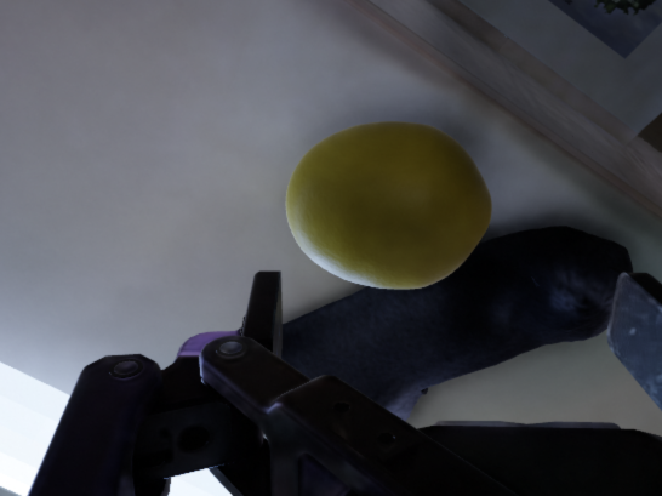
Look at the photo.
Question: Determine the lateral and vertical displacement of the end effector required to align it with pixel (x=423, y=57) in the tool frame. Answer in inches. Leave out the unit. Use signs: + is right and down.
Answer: (0.3, -2.1)

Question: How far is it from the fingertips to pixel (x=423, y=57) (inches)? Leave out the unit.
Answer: 4.3

